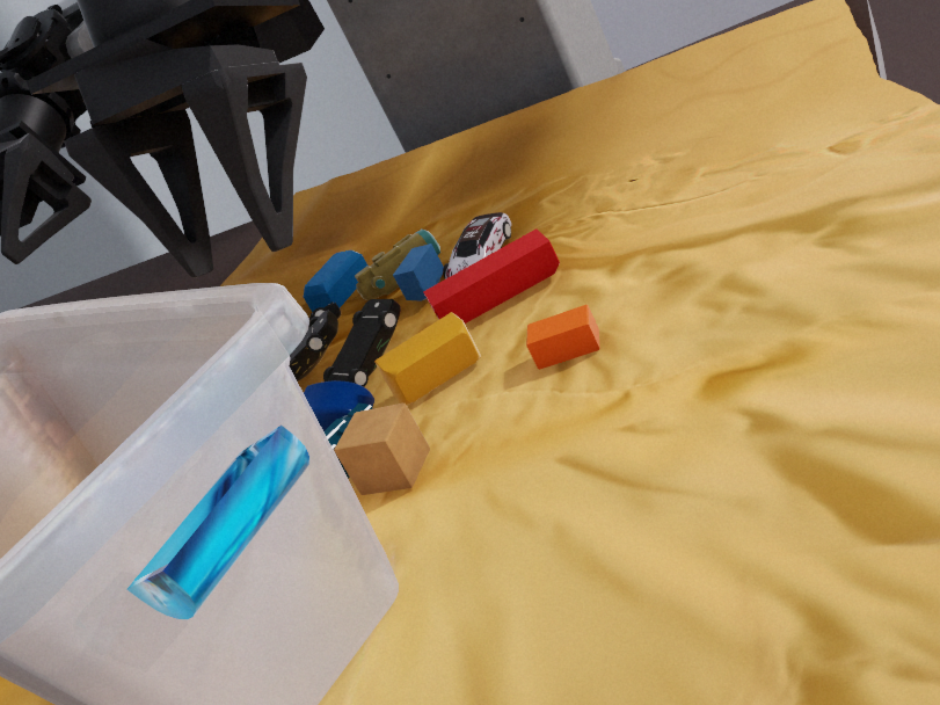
How much is the width of the yellow toy brick located at (431,351), in centimeters? No need to be exact.
Answer:
roughly 3 cm
How much is the width of the brown wooden cube located at (395,463), in centimeters? No need to be exact.
Answer:
roughly 4 cm
How big is the orange toy brick located at (582,334) along its longest side, in centimeters? No need to be exact.
Answer:
It's about 4 cm long.
1 cm of clearance, enough for the orange toy brick located at (582,334)? Answer yes or no.
Answer:
No
What is the Euclidean distance between the yellow toy brick located at (431,351) and the orange toy brick located at (582,334), in centimeters? No need to be exact.
Answer:
Close to 8 cm.
What size is the yellow toy brick located at (431,351) along its longest edge, in centimeters? No need to be exact.
Answer:
Around 5 cm long.
